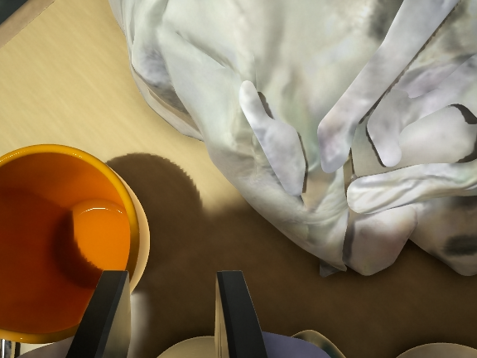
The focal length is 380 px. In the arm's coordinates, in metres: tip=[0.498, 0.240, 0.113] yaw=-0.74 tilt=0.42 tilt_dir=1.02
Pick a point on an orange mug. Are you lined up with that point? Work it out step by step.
Orange mug: pixel (36, 274)
Where the gripper would land: (200, 275)
Error right in the picture ≈ -0.092 m
Error up in the picture ≈ 0.003 m
Picture right, in the arm's axes = (cos(yaw), sin(yaw)) = (cos(-0.74), sin(-0.74)) = (0.738, -0.674)
Picture up, in the arm's axes = (-sin(yaw), cos(yaw)) = (0.674, 0.738)
Move = error right × picture right + error up × picture up = -0.092 × (0.738, -0.674) + 0.003 × (0.674, 0.738) = (-0.066, 0.064) m
Goal = tip + move = (0.498, 0.240) + (-0.066, 0.064) = (0.432, 0.304) m
Length of the move = √((-0.066)² + 0.064²) = 0.092 m
Lined up (within 0.02 m)? 0.092 ≥ 0.02, so no
